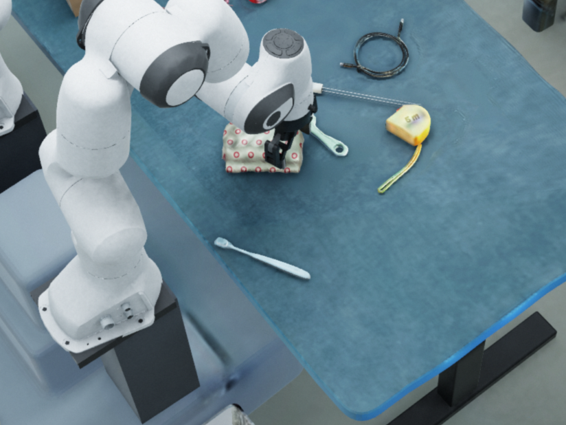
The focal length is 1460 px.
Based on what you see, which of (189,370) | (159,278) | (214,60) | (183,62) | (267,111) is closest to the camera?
(183,62)

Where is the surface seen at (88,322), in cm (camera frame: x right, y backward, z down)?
(-33.5, -251.1, 19.0)

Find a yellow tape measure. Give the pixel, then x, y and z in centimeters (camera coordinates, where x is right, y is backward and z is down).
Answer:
(413, 126), at (24.2, -271.2, -16.0)

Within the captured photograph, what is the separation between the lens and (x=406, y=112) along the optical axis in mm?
2727

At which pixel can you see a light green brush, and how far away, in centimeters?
(325,138), 274.1 centimeters

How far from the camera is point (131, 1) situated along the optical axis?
6.756 feet

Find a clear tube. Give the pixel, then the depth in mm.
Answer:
(332, 90), 2782 mm

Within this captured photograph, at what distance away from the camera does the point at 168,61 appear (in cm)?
201.5

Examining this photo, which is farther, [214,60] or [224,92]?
[224,92]

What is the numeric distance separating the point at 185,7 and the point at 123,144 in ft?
0.734

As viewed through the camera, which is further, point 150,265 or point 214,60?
point 150,265

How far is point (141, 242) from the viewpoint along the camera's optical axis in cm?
226.3

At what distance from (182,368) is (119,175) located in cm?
66.5

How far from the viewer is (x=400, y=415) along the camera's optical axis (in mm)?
3248

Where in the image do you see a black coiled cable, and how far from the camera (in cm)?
(356, 56), 282.7 cm

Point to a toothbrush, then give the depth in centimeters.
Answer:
(288, 269), 261.0 centimeters

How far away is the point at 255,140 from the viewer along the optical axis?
2715 mm

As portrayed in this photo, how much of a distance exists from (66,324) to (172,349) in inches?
11.62

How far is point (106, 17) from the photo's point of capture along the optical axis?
6.747ft

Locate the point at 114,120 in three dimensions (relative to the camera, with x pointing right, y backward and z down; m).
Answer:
(-0.242, -2.090, -0.133)

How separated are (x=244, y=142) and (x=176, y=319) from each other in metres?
0.351

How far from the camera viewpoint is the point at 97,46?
2075 millimetres
